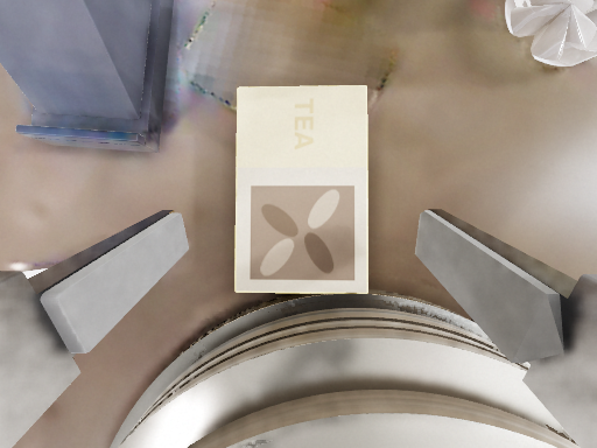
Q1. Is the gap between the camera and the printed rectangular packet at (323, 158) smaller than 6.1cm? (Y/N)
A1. N

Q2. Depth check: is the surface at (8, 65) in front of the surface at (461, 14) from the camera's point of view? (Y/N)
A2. Y

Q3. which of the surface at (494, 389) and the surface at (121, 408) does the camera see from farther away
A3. the surface at (121, 408)

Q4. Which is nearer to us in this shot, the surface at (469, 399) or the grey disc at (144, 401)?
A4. the surface at (469, 399)

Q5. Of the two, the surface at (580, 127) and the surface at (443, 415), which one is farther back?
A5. the surface at (580, 127)

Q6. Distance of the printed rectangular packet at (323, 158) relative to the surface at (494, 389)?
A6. 10.3cm

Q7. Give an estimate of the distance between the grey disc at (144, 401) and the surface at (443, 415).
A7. 12.5cm

